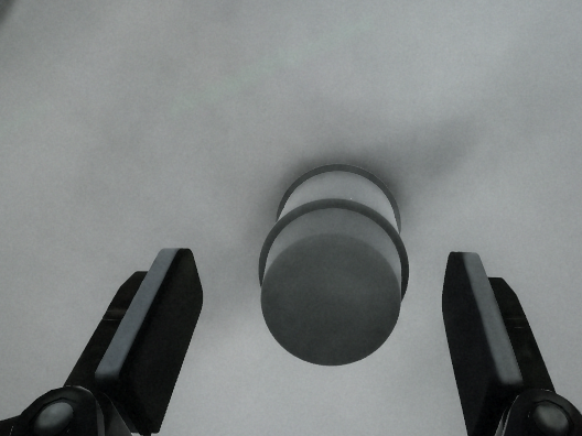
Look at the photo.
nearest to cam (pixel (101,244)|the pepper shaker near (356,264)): the pepper shaker near (356,264)
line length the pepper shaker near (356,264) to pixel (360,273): 2mm
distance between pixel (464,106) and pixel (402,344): 91mm
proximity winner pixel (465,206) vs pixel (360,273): pixel (360,273)
